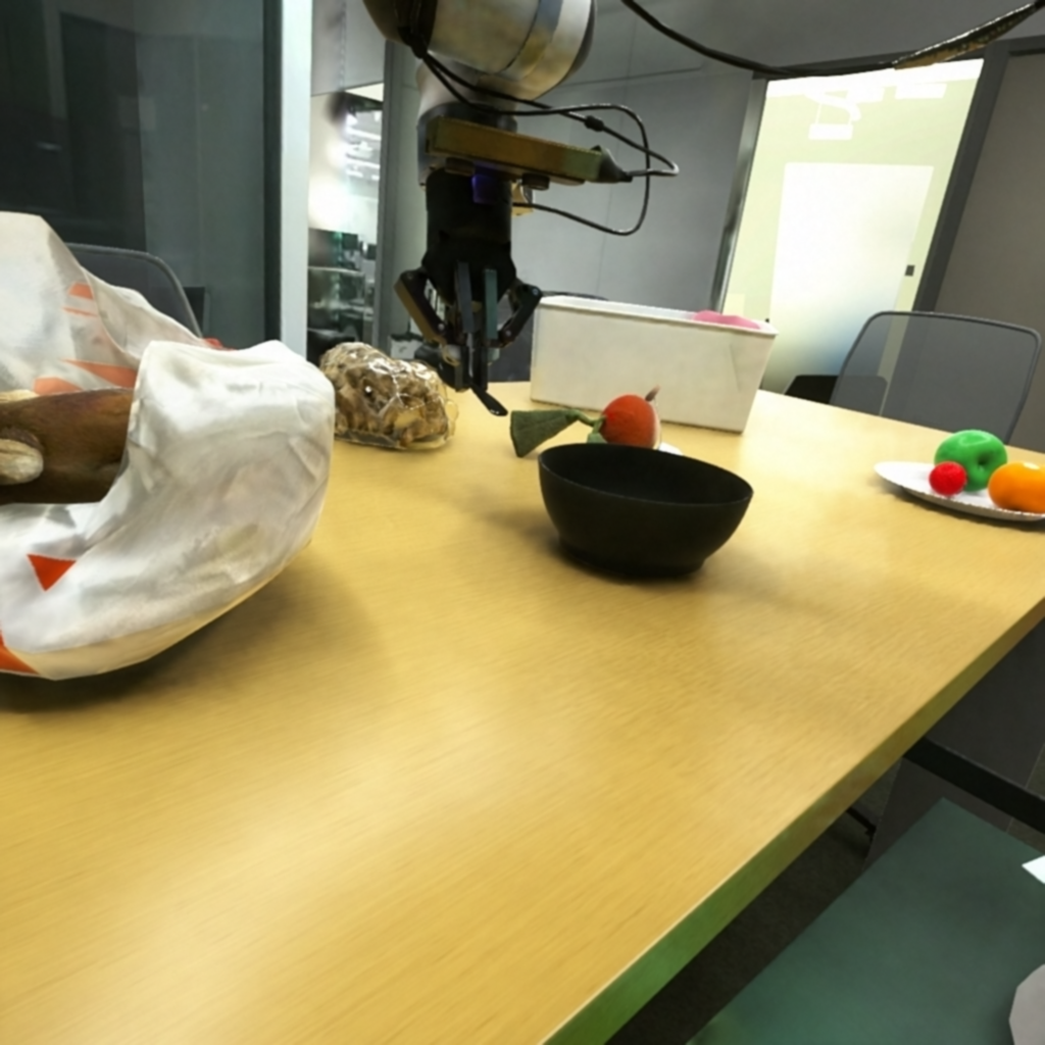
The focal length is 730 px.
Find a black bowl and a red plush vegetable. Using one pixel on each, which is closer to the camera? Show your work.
Black bowl: at (632, 507), depth: about 50.3 cm
Red plush vegetable: at (634, 423), depth: about 81.6 cm
Comparison: 50.3 < 81.6
Closer to the camera: black bowl
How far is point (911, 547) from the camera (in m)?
0.695
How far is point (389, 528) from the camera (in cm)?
58.2
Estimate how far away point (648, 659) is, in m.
0.431
